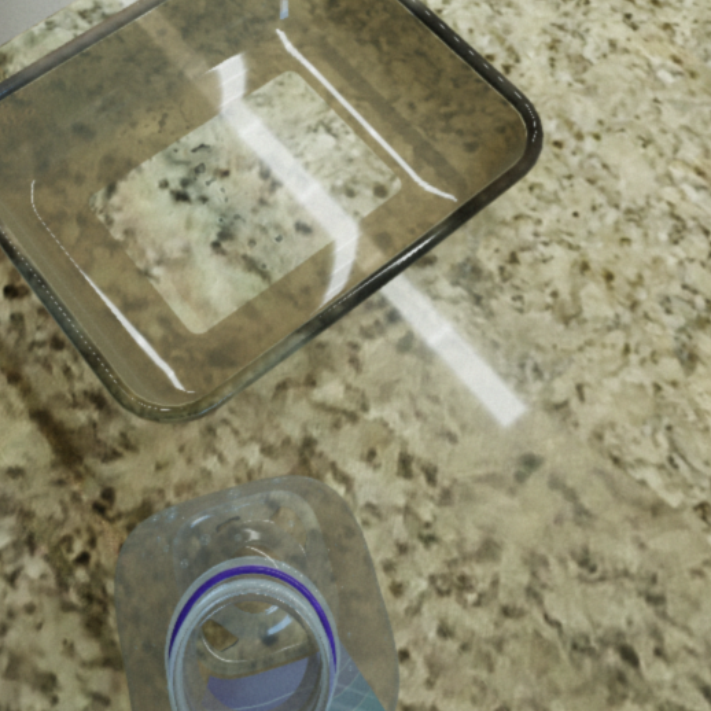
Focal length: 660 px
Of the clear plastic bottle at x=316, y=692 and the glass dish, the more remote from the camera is the glass dish.
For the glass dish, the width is 21.1 cm.
